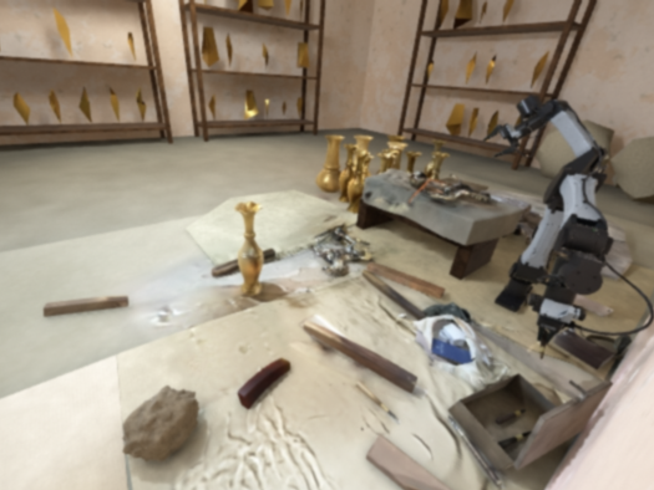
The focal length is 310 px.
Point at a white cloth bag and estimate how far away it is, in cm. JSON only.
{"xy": [470, 372], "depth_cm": 75.9}
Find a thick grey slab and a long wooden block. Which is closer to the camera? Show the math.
Thick grey slab: pixel (434, 212), depth ≈ 113.7 cm
Long wooden block: pixel (374, 361), depth ≈ 74.3 cm
Comparison: 74.3 < 113.7
Closer to the camera: long wooden block
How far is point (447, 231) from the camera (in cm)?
110.6
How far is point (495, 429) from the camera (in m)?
0.652
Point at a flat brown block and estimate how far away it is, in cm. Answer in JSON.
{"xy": [401, 466], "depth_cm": 56.7}
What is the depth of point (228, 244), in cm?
127.6
